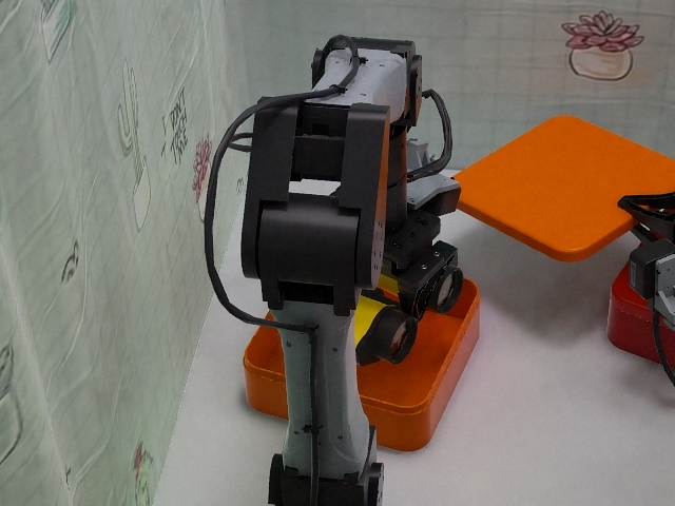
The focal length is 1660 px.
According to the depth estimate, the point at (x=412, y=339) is 148 cm from the camera.
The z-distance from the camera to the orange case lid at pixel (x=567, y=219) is 154 cm.
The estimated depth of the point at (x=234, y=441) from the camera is 152 cm.
